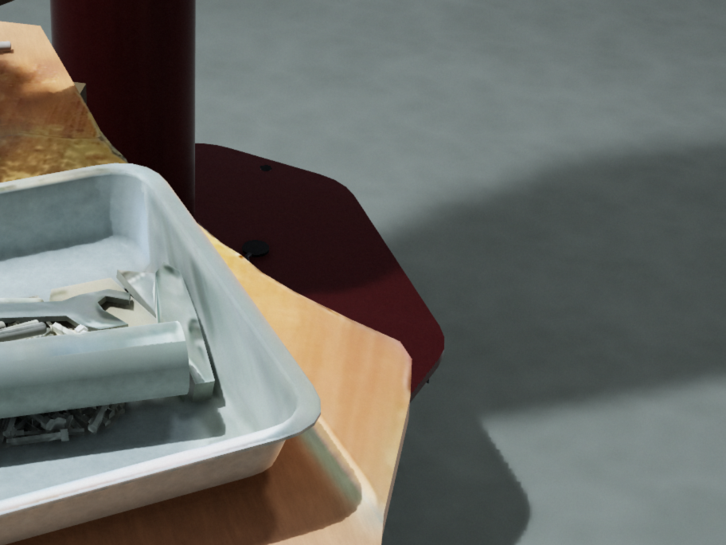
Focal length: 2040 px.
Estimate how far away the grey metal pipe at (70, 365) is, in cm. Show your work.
Real span: about 4.0 cm
Edges: (67, 334), (76, 408)
Apparent span = sqrt((76 - 67)^2 + (408 - 334)^2) = 75 px
Distance = focal length * real span / apparent span = 2040 * 4.0 / 75 = 108.8 cm
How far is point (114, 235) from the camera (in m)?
1.238
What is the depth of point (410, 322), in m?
2.003
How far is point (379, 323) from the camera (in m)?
1.999
